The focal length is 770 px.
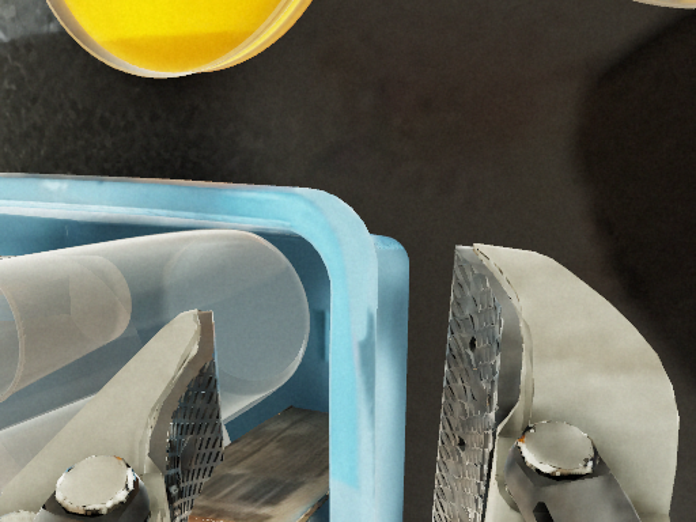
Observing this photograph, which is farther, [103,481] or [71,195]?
[71,195]

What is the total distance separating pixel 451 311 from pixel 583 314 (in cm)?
2.2

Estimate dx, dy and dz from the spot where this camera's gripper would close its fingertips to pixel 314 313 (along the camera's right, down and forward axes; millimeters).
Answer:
(-7, 4, 97)

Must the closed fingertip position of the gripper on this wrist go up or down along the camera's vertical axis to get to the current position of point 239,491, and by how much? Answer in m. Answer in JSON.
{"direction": "down", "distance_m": 0.039}

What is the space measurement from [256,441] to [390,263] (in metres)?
0.061

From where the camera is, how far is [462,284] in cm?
10.2

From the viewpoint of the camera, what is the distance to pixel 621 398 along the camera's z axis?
0.084 meters

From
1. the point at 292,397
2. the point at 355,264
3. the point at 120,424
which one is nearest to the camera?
the point at 120,424

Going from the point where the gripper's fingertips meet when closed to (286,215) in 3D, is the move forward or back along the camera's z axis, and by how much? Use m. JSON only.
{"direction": "forward", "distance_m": 0.021}

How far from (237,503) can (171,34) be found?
141mm

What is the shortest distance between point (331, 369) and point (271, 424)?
71 mm

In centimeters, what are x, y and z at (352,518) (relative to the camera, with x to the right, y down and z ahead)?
(0.1, 5.2, 15.6)

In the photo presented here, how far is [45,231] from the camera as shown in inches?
10.50

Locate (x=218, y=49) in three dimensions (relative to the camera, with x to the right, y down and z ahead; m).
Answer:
(-0.038, -0.062, 0.225)

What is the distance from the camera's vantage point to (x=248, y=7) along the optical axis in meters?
0.219

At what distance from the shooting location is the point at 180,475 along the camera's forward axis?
106 millimetres

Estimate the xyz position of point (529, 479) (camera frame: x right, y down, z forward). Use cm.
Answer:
(1.8, 2.1, 7.5)

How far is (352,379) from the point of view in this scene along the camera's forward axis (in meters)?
0.152

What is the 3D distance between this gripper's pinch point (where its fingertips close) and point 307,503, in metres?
0.050

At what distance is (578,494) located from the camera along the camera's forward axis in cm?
7.1

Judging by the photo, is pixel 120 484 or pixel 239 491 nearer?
pixel 120 484

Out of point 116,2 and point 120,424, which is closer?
point 120,424

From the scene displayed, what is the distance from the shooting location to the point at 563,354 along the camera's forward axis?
8.6cm

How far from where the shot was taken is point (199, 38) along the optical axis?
228 mm

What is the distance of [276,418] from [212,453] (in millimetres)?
109

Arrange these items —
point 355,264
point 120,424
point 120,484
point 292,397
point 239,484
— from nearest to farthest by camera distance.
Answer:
point 120,484, point 120,424, point 355,264, point 239,484, point 292,397

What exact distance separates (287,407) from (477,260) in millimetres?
153
